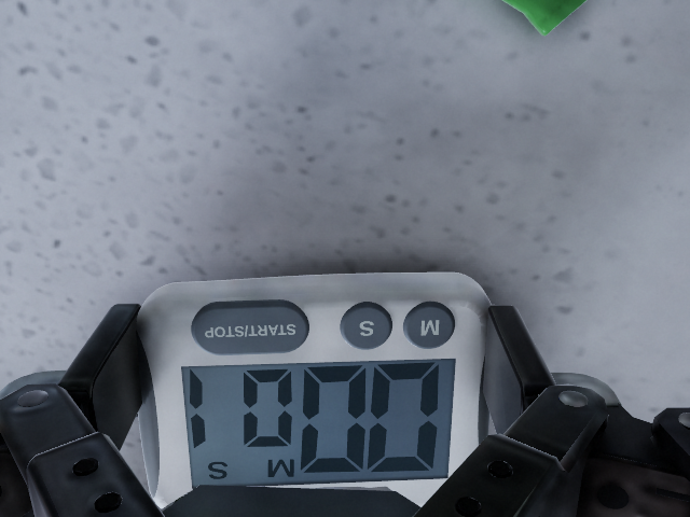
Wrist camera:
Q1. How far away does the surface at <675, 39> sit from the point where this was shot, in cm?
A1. That's 16.1 cm.

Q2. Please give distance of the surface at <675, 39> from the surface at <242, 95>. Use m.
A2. Close to 0.102 m.

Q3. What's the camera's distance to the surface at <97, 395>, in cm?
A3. About 13.3 cm from the camera.

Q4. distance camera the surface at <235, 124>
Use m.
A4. It's roughly 0.167 m from the lens.

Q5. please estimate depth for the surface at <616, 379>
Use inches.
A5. Around 7.6 in.

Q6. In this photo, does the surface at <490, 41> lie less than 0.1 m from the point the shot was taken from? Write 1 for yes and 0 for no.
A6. 0

